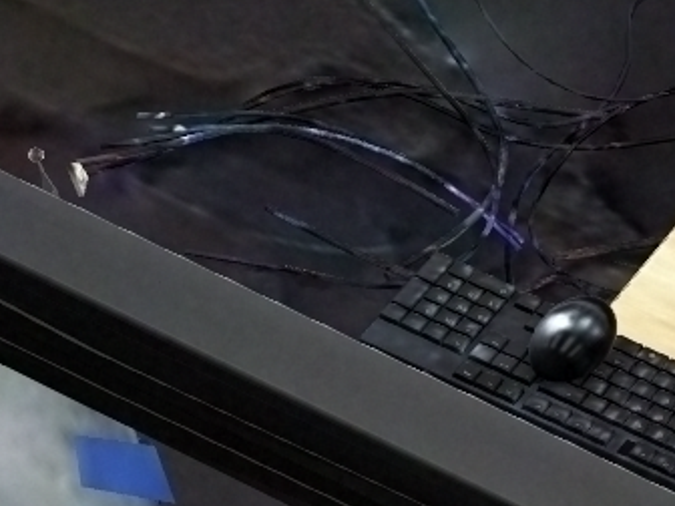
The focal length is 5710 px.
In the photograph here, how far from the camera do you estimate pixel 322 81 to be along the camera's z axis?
5.913 metres

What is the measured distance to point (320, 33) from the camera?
19.694 ft

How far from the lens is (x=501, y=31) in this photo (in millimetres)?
6023

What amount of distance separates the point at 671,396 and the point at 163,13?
161.2 centimetres

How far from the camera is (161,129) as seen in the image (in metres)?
5.784

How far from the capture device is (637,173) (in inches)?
231.58

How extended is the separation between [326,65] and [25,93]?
0.318m

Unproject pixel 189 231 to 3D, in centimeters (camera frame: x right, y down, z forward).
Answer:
(-14.9, -2.1, 577.8)

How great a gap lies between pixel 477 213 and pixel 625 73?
270mm

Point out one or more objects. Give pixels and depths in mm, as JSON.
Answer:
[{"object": "computer mouse", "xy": [567, 346], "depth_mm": 4495}]

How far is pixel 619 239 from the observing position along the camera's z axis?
228.76 inches

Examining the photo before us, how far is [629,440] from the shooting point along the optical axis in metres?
4.468

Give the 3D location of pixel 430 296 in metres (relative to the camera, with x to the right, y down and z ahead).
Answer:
(0.075, 0.035, 4.565)

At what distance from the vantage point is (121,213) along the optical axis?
579.0cm
